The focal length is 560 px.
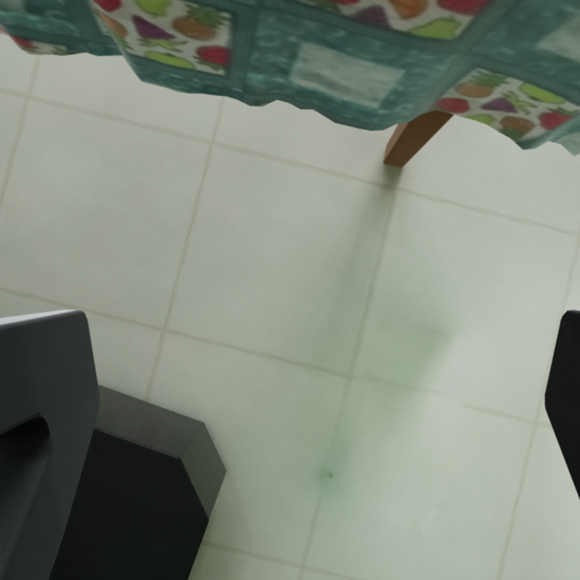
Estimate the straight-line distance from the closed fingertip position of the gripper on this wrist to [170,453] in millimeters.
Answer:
684

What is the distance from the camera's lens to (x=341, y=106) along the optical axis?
0.362m

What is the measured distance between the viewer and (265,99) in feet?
1.241

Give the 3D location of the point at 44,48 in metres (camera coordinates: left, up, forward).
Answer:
(0.167, 0.164, 0.379)

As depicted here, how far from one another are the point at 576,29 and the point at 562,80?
0.046 m

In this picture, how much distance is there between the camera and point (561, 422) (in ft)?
0.228

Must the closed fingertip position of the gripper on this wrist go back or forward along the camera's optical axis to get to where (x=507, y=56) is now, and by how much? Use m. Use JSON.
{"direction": "forward", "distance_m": 0.224}

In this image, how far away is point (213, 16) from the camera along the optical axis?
0.968ft

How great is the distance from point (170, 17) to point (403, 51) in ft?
0.413

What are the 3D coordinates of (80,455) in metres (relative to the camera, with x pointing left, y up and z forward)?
(0.025, -0.020, 0.067)

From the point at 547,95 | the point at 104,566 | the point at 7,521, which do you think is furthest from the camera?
the point at 104,566

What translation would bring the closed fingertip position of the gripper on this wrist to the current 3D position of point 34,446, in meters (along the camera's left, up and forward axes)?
(0.031, -0.008, -0.013)

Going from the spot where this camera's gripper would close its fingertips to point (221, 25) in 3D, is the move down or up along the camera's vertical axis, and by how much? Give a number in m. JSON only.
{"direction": "up", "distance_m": 0.151}

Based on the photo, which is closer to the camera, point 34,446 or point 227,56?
point 34,446

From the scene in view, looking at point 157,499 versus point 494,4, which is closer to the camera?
point 494,4

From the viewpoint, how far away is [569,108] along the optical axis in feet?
1.052

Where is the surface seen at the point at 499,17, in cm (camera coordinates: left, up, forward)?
(-9.9, 12.8, 26.3)

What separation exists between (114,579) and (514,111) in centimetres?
69.2

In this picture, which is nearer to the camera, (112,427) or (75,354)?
(75,354)

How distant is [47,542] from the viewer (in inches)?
2.30

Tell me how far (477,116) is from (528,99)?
50mm

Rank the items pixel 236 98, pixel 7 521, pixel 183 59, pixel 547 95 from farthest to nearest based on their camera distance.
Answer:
pixel 236 98 > pixel 183 59 > pixel 547 95 > pixel 7 521

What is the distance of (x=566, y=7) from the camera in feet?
0.802

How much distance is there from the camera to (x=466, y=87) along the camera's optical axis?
0.343 metres

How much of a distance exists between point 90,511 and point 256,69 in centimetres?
59.6

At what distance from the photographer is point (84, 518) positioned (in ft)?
2.306

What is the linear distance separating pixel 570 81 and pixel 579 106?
0.023 metres
